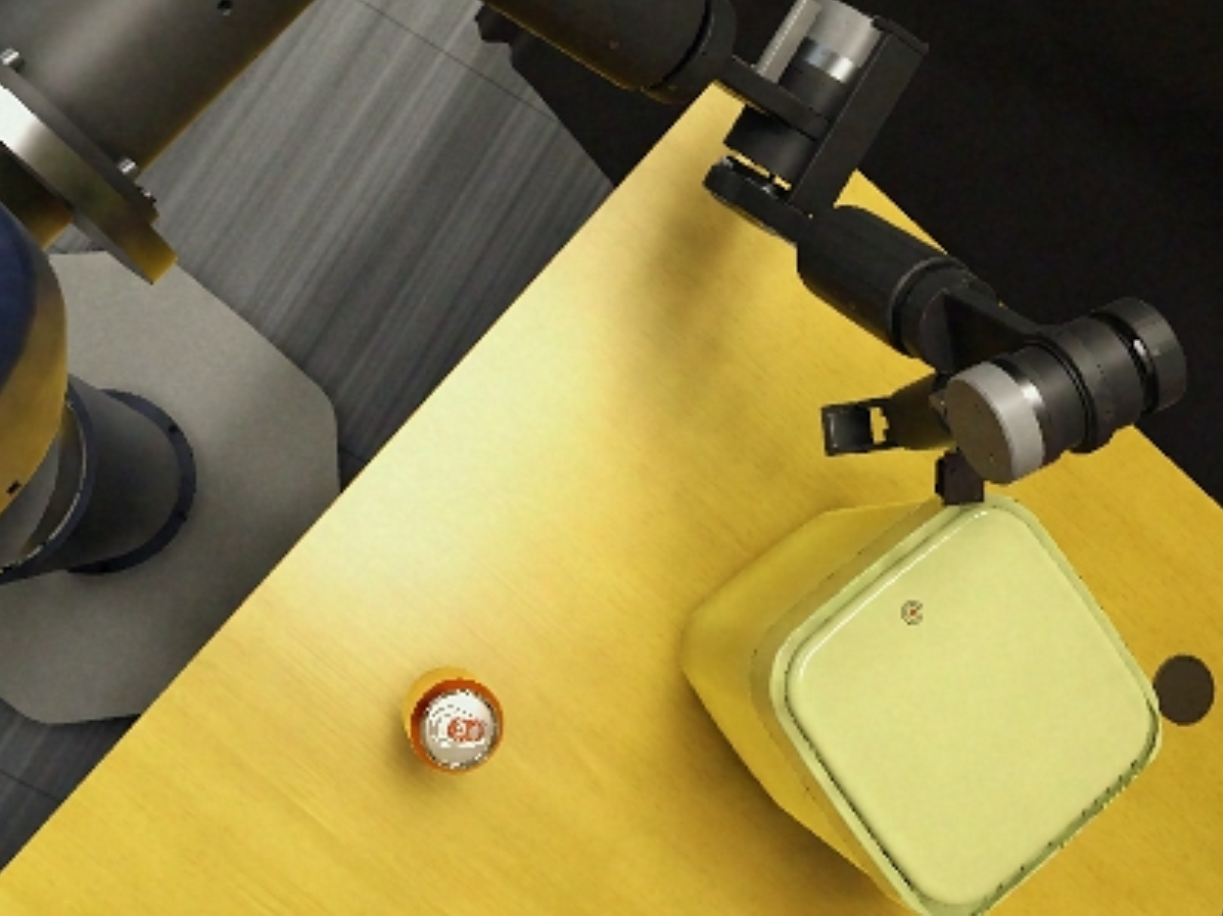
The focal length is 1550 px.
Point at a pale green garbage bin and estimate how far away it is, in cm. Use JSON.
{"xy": [847, 703], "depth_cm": 93.7}
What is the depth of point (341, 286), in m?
1.920
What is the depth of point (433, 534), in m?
1.176
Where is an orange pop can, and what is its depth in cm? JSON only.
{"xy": [467, 727], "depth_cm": 105.7}
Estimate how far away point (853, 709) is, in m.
0.937
